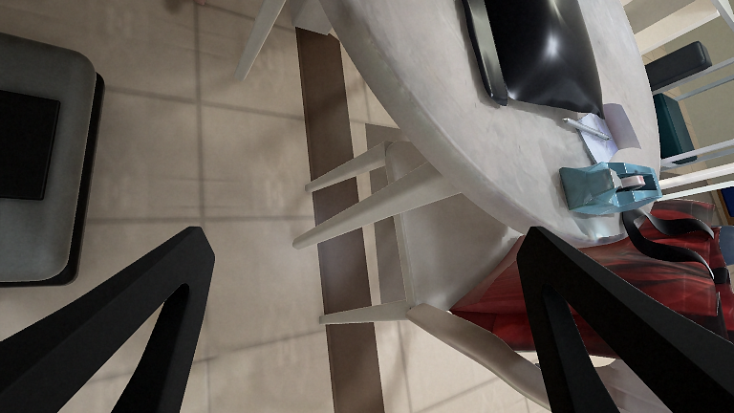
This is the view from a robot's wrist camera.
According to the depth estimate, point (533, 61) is 435mm from the camera.
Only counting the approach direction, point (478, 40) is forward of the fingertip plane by 391mm.
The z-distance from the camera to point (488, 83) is 412mm.
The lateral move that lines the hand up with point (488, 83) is 150mm to the right.
